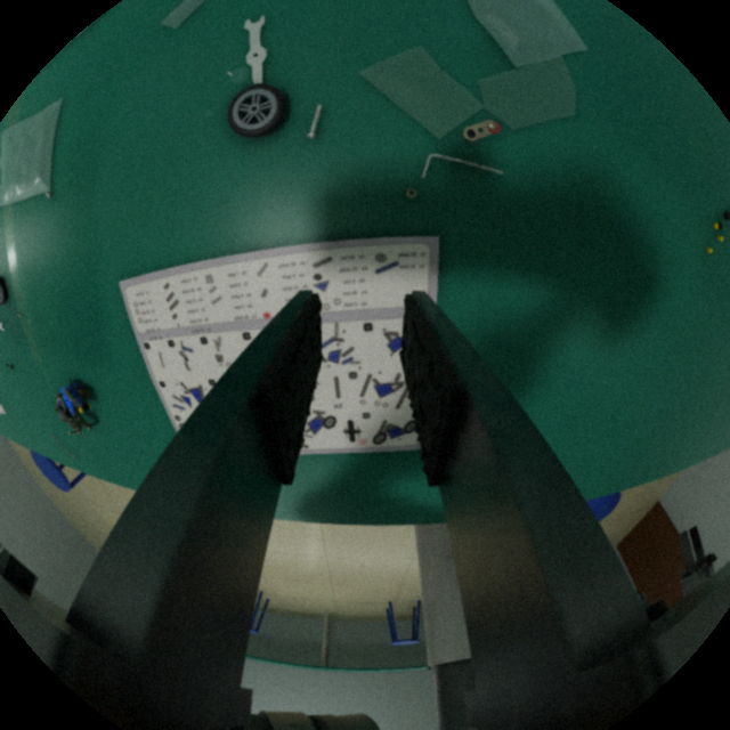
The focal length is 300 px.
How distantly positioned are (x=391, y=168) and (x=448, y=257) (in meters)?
0.064

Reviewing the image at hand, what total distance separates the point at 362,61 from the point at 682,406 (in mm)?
501

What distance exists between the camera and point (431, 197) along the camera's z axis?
0.155m

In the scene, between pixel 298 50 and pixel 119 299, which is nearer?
pixel 298 50

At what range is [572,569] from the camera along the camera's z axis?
16 millimetres

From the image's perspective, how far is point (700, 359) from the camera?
0.670ft

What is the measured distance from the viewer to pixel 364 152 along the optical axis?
0.143 metres

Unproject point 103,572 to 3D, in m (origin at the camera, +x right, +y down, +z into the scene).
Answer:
(-0.022, 0.017, 0.014)

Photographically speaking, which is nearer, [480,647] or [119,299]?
[480,647]

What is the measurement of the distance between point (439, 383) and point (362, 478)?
0.246 meters

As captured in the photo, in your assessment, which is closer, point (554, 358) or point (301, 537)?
point (554, 358)

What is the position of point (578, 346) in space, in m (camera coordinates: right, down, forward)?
(0.172, -0.015, 0.201)

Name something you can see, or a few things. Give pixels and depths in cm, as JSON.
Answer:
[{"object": "pale translucent sheet", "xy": [412, 79], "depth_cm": 11.6}]

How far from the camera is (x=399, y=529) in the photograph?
159.9cm

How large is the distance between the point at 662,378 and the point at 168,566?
39.5cm

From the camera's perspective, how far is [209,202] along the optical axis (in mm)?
154

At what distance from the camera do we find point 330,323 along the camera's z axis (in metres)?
0.192

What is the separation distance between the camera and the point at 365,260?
173mm
